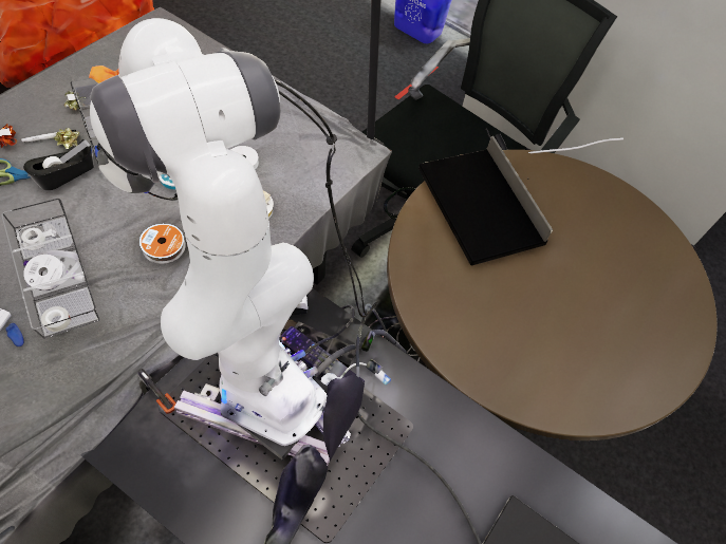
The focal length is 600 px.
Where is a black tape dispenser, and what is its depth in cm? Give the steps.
Position in the image: (42, 176)
Edge pixels: (56, 154), (66, 182)
Size in pixels = √((66 - 56)² + (182 - 154)²) = 30 px
True size ≈ 7.2 cm
Depth = focal length · true size / size in pixels = 600 · 7.2 / 30 = 144.0 cm
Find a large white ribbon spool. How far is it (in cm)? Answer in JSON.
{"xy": [36, 277], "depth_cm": 134.4}
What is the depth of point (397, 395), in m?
1.354
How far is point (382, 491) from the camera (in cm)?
124.1
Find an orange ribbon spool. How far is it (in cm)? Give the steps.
Position in the image: (161, 248)
Edge pixels: (156, 225), (169, 263)
Size in pixels = √((169 - 156)² + (263 - 225)²) = 40 px
True size ≈ 10.2 cm
Depth = focal length · true size / size in pixels = 600 · 10.2 / 40 = 153.0 cm
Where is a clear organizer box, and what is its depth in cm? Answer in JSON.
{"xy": [64, 288], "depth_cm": 135.9}
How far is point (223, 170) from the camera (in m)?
0.701
